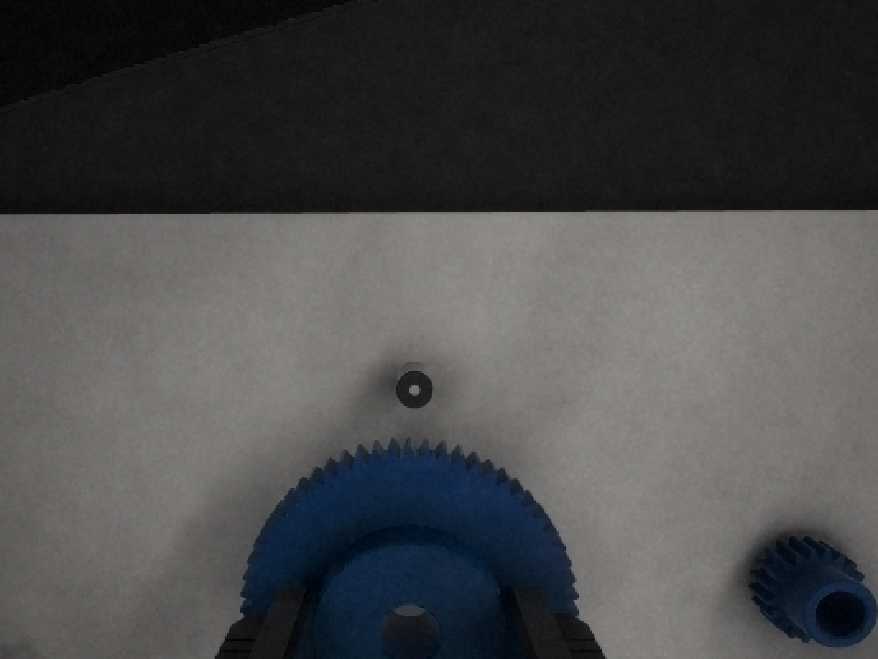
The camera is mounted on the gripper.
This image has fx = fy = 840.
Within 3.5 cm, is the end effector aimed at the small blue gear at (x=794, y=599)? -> no
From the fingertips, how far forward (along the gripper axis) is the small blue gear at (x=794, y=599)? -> 3.4 cm
